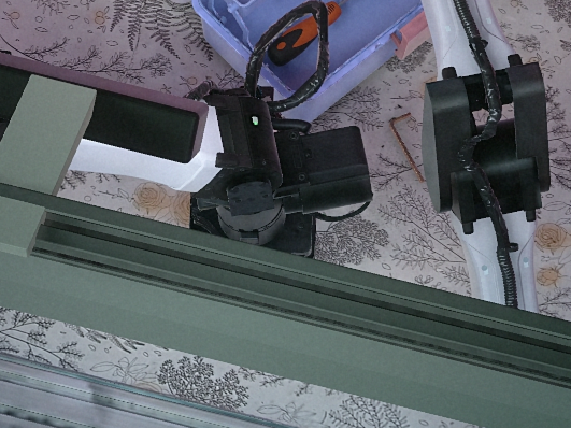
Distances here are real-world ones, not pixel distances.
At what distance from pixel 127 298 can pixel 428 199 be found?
3.586 feet

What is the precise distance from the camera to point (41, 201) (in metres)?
1.81

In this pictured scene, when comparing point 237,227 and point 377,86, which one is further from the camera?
point 377,86

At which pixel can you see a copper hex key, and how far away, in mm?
(402,145), 2899 mm

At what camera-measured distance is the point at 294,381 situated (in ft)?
9.20

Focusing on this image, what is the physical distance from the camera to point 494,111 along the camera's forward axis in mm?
2453

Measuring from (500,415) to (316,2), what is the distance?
891 mm

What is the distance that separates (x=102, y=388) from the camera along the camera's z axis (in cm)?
279.9

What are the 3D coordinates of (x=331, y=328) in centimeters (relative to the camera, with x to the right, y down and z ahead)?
(2.6, 6.4, 180.2)

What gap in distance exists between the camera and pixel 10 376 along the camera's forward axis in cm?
281.3

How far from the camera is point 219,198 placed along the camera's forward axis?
100.99 inches

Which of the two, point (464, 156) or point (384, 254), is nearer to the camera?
point (464, 156)

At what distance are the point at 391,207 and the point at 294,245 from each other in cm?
19.7

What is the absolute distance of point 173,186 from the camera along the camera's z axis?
2537 millimetres

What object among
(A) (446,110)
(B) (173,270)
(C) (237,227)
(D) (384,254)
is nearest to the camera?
(B) (173,270)

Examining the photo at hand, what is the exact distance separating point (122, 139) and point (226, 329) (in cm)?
15.0

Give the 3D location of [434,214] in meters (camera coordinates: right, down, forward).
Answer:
(0.133, 0.000, 2.874)

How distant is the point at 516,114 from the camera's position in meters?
2.48
